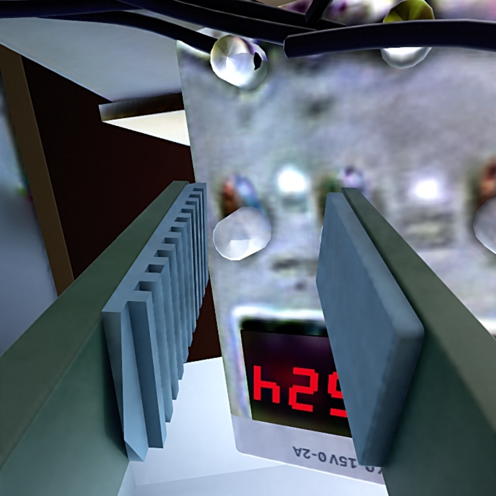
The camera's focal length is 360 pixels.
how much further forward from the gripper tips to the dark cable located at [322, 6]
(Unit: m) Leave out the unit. 0.019
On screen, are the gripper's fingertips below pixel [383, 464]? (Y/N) N
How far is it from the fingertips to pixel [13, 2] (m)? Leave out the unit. 0.092
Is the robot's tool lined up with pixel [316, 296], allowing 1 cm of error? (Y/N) N
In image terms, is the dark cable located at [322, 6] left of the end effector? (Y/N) N
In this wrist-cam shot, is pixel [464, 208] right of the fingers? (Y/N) Y
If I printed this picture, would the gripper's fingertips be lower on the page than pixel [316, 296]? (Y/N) N
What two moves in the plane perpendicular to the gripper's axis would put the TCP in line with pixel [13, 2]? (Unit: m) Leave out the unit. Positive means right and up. -0.067, 0.050
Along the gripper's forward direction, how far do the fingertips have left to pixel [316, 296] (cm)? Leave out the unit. 2.0
